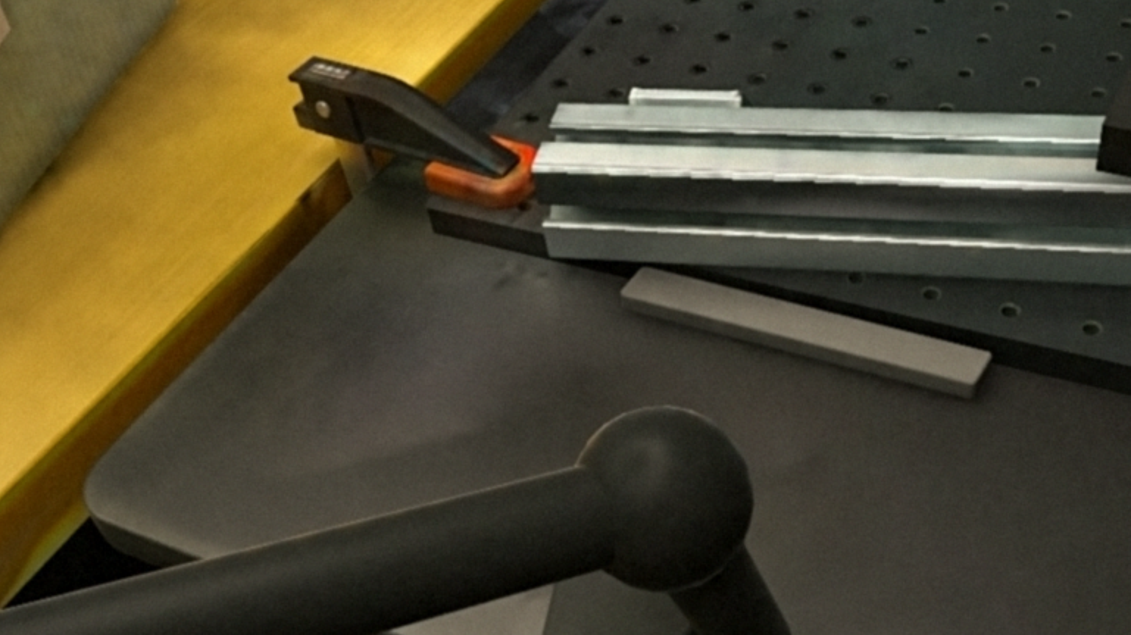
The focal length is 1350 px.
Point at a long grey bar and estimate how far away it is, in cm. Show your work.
Pixel: (684, 291)
Edge pixels: (625, 287), (986, 377)
Apparent size = √((986 − 625)² + (377 − 287)²) = 372 px
Physical size ≈ 12.5 cm
Depth = focal length × physical size ÷ apparent size = 1350 × 12.5 ÷ 372 = 45.4 cm
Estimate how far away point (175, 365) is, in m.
0.50
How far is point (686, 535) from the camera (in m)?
0.24
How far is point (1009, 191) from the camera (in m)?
0.41
